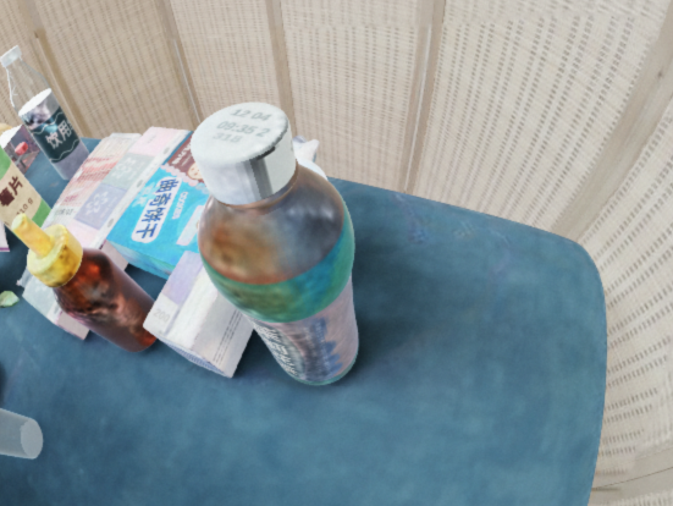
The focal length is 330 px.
Between the dark bottle at (x=121, y=302) and the drink bottle at (x=286, y=296), the one that comes first in depth is the drink bottle.
The distance of the drink bottle at (x=286, y=296) from the clear cup at (x=10, y=441) is about 0.310 m.
The distance between the lens and the clear cup at (x=10, y=441) is 0.151 m.
